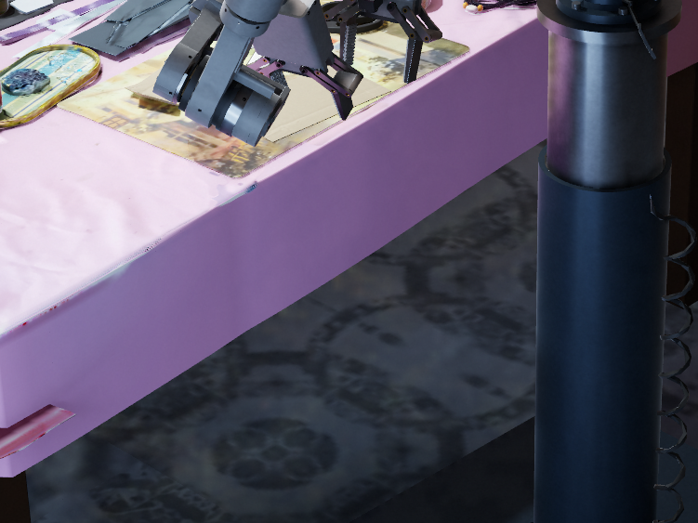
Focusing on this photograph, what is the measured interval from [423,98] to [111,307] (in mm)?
600

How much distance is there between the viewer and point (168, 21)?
3.62 metres

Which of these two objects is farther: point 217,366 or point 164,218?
point 217,366

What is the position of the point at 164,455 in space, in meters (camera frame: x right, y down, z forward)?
(-0.282, 0.296, 3.961)

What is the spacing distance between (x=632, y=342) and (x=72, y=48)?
96.1 cm

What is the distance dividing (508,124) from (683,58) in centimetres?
40.0

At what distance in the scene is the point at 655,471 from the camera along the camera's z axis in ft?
10.49

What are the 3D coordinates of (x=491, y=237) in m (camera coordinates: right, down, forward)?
(0.247, -0.042, 4.507)

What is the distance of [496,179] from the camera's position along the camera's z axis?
184.46 inches

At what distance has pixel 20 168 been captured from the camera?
3291 mm

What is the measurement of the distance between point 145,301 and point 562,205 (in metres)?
0.53

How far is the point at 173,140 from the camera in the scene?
10.960ft

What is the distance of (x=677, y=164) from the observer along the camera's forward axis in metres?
4.17

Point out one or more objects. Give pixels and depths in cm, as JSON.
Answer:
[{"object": "dark card", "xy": [136, 26], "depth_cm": 360.8}, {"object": "purple ribbon strip", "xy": [60, 19], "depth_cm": 366.3}, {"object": "dark blue ornament", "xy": [36, 81], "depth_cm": 346.0}]

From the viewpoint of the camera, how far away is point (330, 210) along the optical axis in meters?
3.38

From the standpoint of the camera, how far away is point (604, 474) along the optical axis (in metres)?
3.15

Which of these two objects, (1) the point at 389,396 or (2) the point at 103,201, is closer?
(2) the point at 103,201

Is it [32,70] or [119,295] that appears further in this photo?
[32,70]
